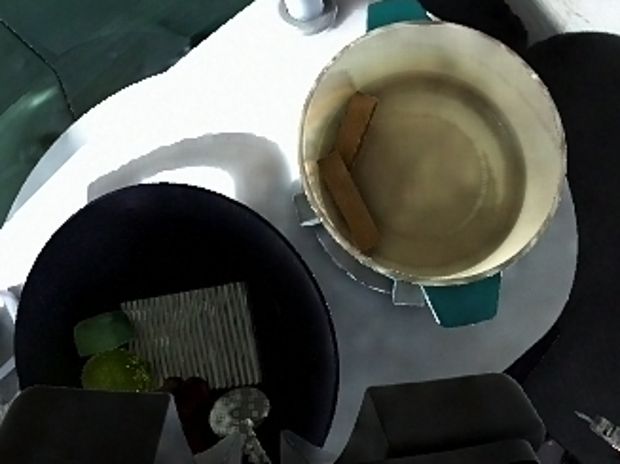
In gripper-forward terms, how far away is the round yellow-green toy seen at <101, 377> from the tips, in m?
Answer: Something like 0.073 m.
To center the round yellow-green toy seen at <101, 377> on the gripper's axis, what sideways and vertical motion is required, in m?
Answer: Move 0.083 m left and 0.042 m down.
